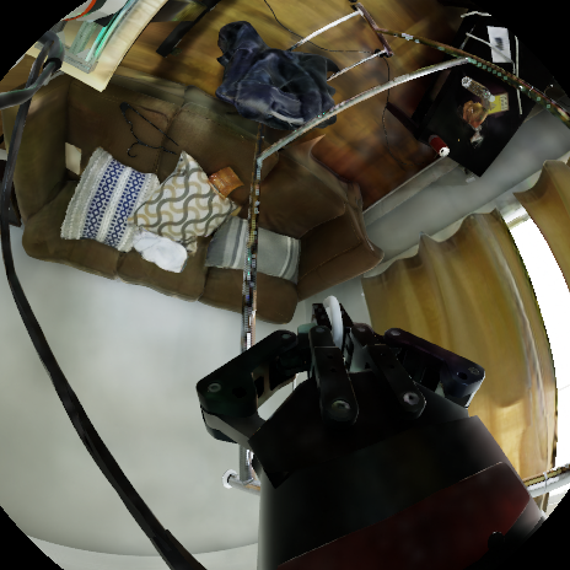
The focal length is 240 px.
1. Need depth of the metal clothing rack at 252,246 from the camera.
The depth is 47.3 cm.
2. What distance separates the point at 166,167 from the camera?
Looks like 103.0 cm.
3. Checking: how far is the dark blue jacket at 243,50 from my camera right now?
It's 63.6 cm away.
